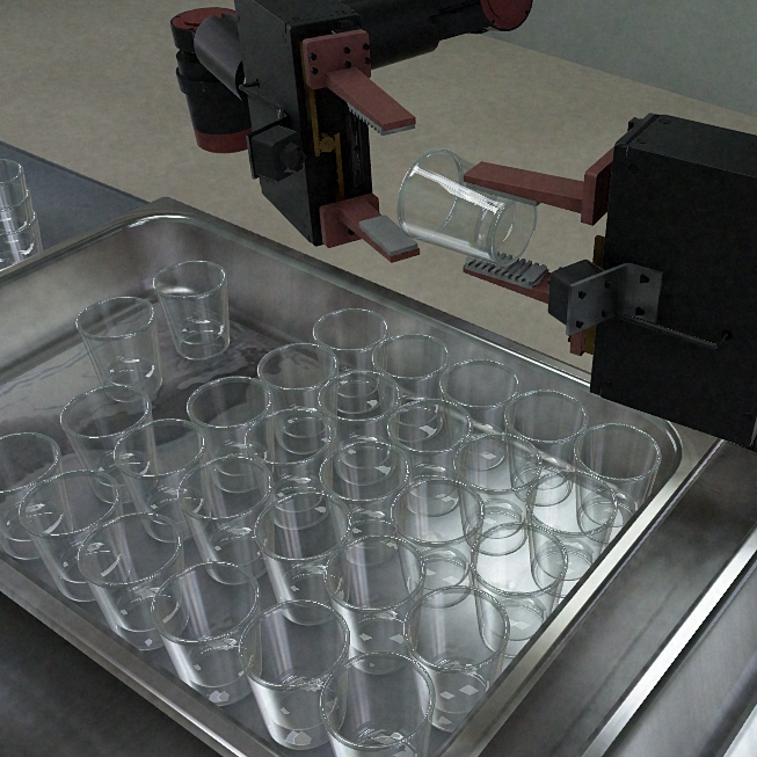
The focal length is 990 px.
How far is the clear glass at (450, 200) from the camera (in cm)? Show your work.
Actual size: about 7.3 cm
Edge pixels: (401, 185), (535, 227)
Apparent size = sqrt((535 - 401)^2 + (227 - 185)^2) = 140 px
Depth = focal length * actual size / apparent size = 990 * 7.3 / 140 = 51.6 cm
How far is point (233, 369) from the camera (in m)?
0.735
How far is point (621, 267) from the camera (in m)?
0.460
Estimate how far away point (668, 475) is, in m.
0.568
